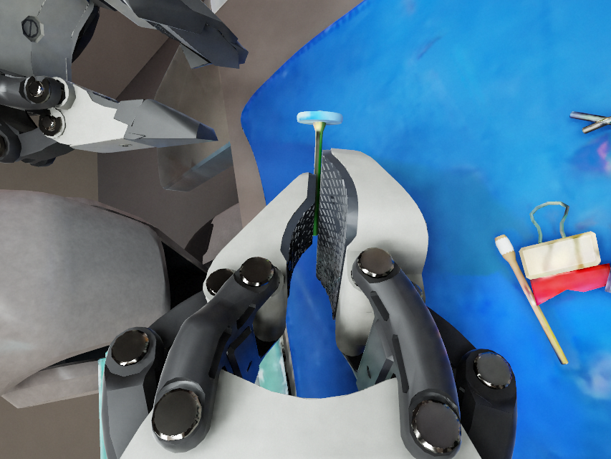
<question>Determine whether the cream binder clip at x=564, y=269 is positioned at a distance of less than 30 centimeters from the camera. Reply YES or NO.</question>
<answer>YES</answer>
